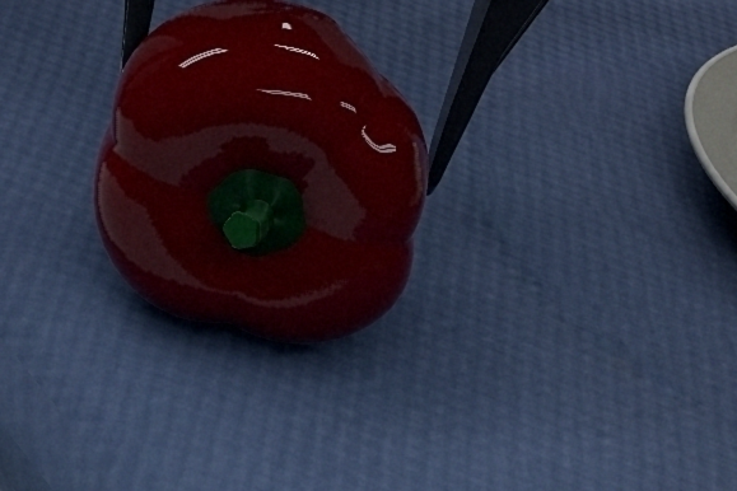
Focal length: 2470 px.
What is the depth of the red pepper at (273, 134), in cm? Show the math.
Real span ~ 7.4 cm
Edge pixels: (227, 323), (305, 6)
Apparent span = sqrt((305 - 227)**2 + (323 - 6)**2) = 326 px
Depth = focal length * real span / apparent span = 2470 * 7.4 / 326 = 56.1 cm
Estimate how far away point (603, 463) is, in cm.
57.9
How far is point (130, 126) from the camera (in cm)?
54.6
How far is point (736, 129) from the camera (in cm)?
71.2
